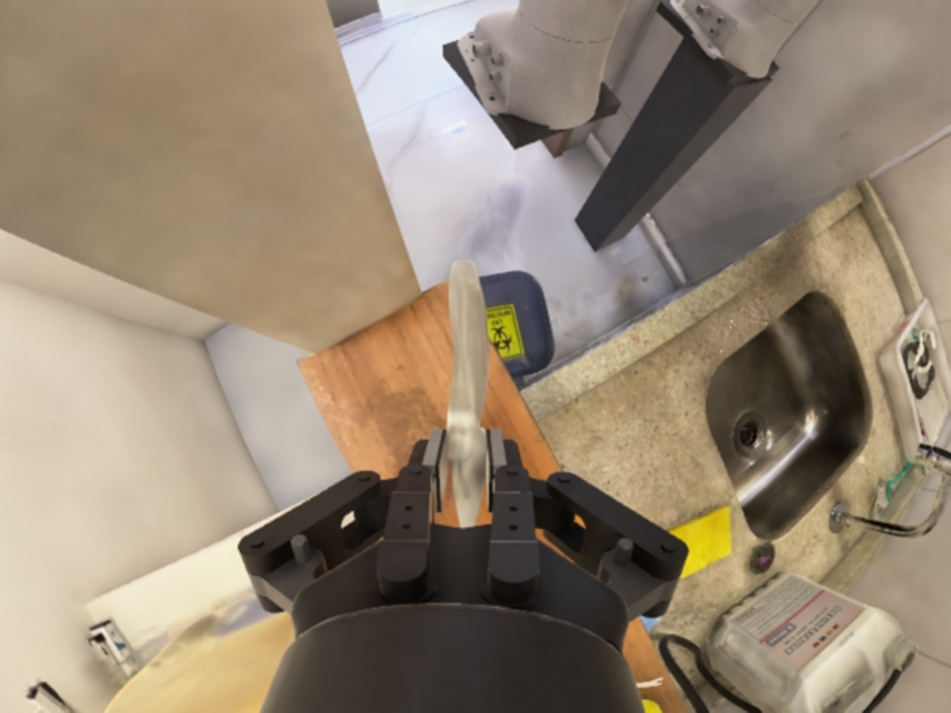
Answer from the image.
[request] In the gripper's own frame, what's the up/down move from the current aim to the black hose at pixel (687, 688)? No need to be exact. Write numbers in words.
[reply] Fourteen inches down.
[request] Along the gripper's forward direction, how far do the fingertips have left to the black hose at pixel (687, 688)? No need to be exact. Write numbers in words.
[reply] Two inches.
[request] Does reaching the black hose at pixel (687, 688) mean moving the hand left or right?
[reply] Right.
